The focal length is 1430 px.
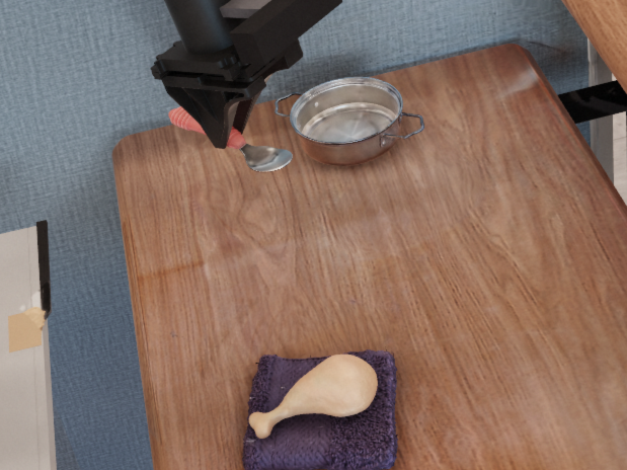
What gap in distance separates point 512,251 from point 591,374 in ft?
0.481

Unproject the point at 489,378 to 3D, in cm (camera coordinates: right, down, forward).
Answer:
(12.6, 10.2, 102.1)

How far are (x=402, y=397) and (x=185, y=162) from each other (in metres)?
0.365

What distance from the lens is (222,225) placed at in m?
1.205

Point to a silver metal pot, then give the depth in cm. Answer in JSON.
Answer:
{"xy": [339, 136], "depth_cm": 127.4}

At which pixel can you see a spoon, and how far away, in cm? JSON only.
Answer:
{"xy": [260, 161], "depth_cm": 117.3}

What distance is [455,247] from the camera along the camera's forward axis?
1136mm

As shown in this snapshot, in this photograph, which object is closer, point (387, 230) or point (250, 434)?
point (250, 434)

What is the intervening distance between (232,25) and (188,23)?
33 mm

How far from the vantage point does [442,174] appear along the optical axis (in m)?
1.210

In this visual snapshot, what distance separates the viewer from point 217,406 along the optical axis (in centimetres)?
104.2

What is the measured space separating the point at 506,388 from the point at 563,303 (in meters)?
0.095

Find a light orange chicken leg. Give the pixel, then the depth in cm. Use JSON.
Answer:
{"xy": [333, 393], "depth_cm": 97.4}

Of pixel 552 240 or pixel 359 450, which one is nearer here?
pixel 359 450

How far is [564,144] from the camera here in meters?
1.216

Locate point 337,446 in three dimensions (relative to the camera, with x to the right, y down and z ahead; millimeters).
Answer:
(16, 143, 969)

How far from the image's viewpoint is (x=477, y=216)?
3.809ft

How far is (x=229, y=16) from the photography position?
3.523ft

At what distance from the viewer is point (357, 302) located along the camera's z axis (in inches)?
43.49
